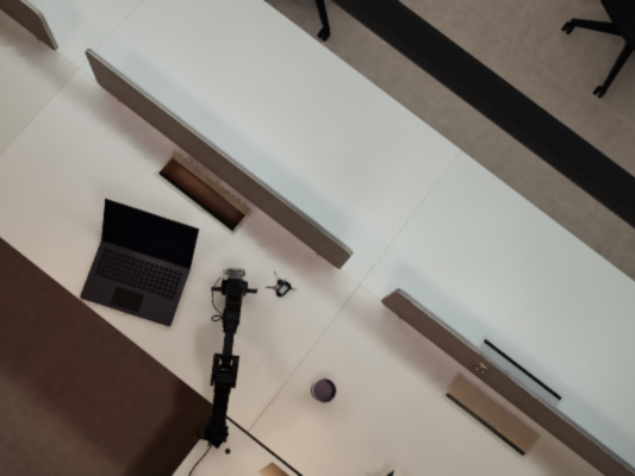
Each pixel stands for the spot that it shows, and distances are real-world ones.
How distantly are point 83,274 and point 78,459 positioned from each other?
1.061 m

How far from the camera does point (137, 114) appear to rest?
10.108 ft

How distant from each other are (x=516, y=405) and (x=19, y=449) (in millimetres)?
2179

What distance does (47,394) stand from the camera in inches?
139.91

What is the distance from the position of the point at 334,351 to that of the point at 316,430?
0.299 meters

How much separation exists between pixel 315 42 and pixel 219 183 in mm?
721

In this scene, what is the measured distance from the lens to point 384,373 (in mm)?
2993

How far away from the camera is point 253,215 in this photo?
3.054 m

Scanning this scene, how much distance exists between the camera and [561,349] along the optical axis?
3.091 metres

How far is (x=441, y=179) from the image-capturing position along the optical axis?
3173mm

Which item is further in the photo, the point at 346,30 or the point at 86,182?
the point at 346,30

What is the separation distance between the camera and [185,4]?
3.195 m

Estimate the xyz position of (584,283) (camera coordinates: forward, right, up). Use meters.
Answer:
(3.154, 1.068, -0.184)

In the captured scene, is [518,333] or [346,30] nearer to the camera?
[518,333]

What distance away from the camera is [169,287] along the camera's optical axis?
2946mm

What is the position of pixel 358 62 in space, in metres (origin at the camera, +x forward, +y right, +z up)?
(4.048, 0.209, 0.908)

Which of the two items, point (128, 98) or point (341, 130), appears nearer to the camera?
point (128, 98)
